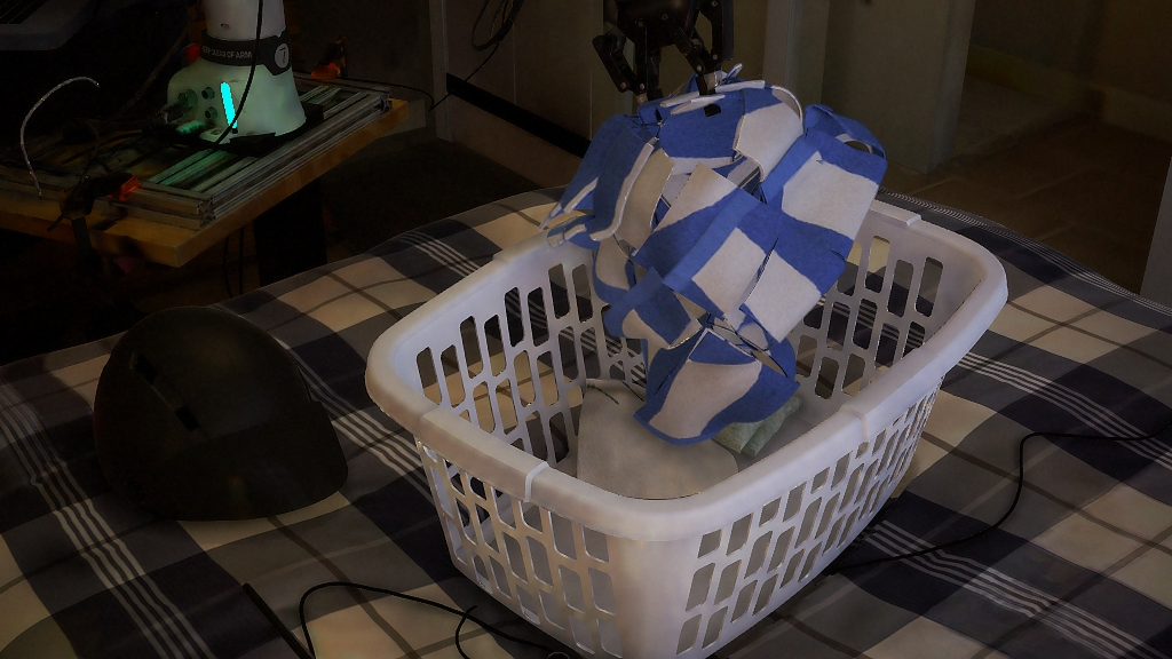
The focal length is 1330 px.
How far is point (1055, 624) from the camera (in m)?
1.196
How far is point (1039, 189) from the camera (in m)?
2.835
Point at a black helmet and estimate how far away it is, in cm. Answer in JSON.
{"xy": [210, 443], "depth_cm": 129.7}
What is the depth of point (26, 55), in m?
1.923
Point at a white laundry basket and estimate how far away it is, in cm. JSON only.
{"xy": [567, 580], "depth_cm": 129.4}
